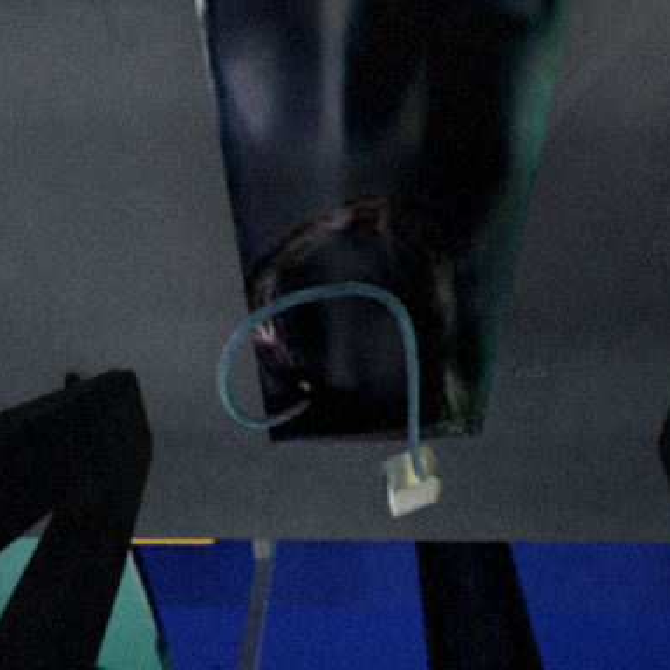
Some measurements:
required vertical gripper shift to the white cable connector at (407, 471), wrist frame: down by 44 mm
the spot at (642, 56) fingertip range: 147 mm
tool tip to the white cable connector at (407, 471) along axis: 33 mm
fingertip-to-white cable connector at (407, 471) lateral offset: right by 4 mm
